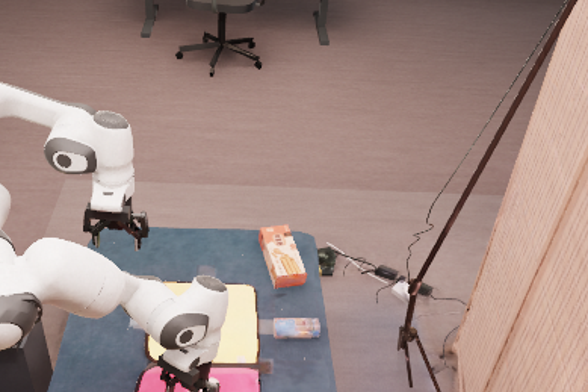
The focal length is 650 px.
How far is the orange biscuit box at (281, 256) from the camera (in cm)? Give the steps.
Physical size ≈ 9.9 cm
Edges: (266, 261), (297, 251)
Size in pixels = √((297 − 266)² + (261 − 251)²) = 33 px
Distance = focal length × physical size ÷ size in pixels = 650 × 9.9 ÷ 33 = 195.0 cm
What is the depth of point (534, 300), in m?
1.79
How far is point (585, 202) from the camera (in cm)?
153.3
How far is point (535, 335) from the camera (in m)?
1.74
